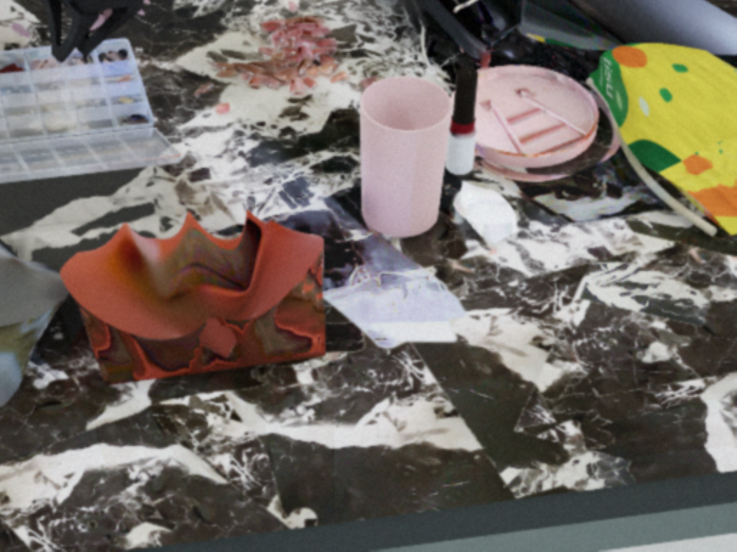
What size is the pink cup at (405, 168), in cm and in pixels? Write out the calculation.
Physical span: about 14.2 cm
Endpoints: (405, 75), (405, 236)
Span in the image = 236 - 75 = 161 px
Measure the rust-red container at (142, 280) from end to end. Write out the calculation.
Physical span: about 21.2 cm
Endpoints: (78, 308), (322, 275)
Span in the image = sqrt((322 - 78)^2 + (308 - 275)^2) = 246 px
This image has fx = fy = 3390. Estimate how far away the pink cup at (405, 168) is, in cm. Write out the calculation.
Depth = focal length * physical span / span in the image = 3390 * 14.2 / 161 = 299.0 cm
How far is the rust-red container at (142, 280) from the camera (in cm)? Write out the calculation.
Depth = focal length * physical span / span in the image = 3390 * 21.2 / 246 = 292.1 cm
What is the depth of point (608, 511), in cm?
275.0
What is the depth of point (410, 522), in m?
2.733
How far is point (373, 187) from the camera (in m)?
2.979
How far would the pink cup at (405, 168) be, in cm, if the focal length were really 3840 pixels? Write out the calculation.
Depth = focal length * physical span / span in the image = 3840 * 14.2 / 161 = 338.7 cm
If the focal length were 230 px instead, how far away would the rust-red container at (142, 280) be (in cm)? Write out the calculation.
Depth = focal length * physical span / span in the image = 230 * 21.2 / 246 = 19.8 cm
